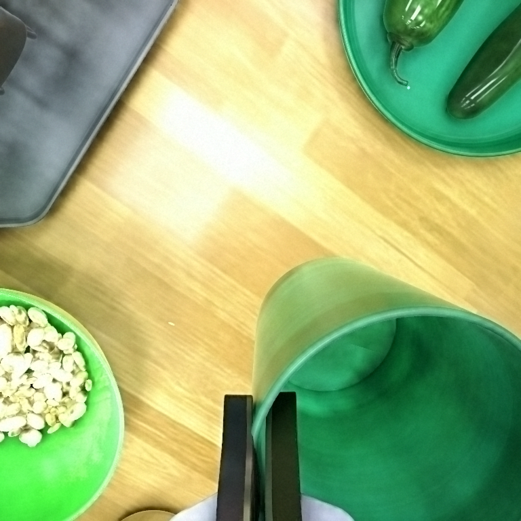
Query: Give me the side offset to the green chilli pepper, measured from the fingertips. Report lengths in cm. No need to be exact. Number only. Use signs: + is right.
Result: 8
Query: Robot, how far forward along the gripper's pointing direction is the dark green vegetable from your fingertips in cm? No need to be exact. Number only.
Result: 23
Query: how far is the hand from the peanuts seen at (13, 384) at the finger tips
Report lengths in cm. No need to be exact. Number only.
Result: 25
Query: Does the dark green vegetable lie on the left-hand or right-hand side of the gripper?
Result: right
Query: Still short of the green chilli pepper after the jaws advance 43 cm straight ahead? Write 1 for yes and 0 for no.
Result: 0
